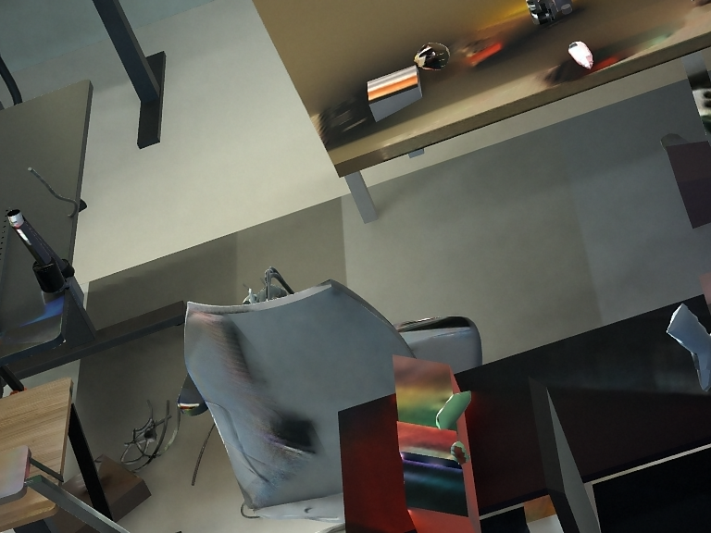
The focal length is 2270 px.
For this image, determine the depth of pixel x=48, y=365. 6.09 metres.
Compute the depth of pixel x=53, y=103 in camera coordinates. 5.77 metres.
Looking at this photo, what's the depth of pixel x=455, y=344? 4.77 metres.
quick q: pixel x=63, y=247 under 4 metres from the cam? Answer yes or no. No.
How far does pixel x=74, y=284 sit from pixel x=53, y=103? 0.94 metres.
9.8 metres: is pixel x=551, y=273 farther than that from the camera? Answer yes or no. No.
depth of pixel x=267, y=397 4.40 metres.
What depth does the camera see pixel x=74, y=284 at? 4.96 metres.
